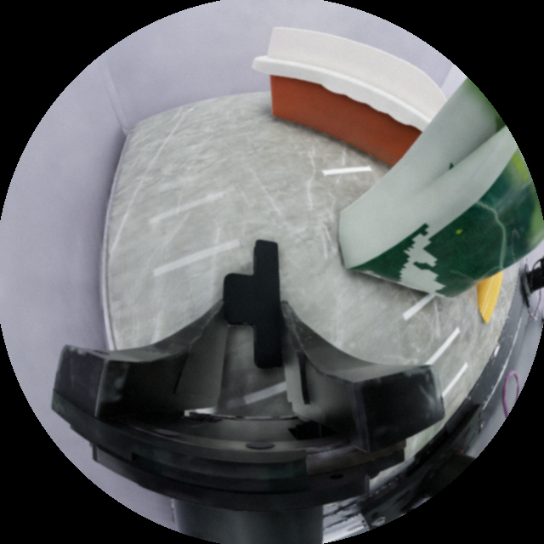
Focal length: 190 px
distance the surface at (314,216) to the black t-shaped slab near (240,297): 11.1 centimeters.
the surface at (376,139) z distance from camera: 20.2 centimeters.
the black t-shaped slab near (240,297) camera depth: 13.3 centimeters.
